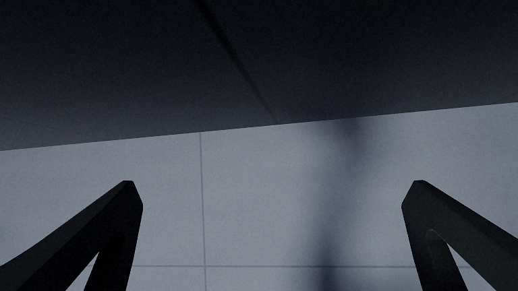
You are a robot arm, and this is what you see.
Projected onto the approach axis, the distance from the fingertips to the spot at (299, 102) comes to 14.1 inches.
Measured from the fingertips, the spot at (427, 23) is 10.1 inches away.
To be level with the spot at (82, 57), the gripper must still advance 8.6 inches.
